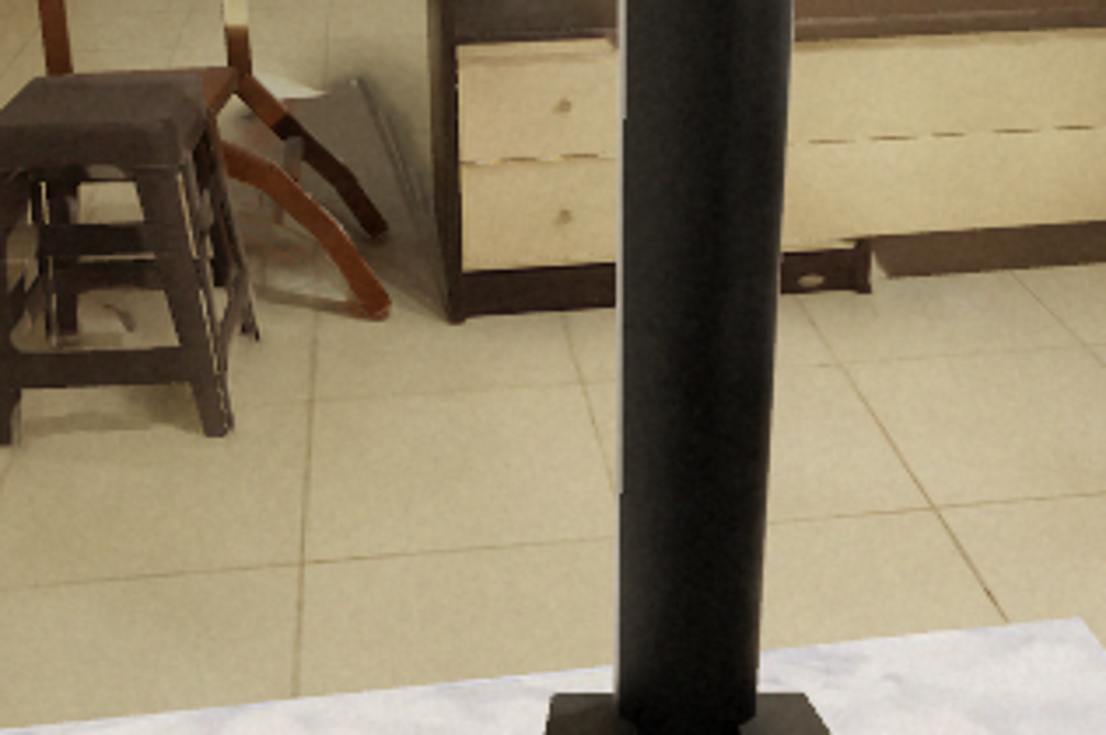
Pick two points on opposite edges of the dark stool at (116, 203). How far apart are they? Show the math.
Real span ≈ 44.8 cm
Edges: (109, 74), (127, 384)
Span in the image = √((127 − 109)² + (384 − 74)²) = 311 px
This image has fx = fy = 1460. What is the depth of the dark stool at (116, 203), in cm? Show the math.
Distance = focal length × real span ÷ span in the image = 1460 × 44.8 ÷ 311 = 210.3 cm
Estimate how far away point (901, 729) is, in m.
0.498
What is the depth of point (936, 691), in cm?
51.6
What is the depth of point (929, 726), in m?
0.500
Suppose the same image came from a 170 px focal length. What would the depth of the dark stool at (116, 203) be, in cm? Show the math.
Distance = focal length × real span ÷ span in the image = 170 × 44.8 ÷ 311 = 24.5 cm
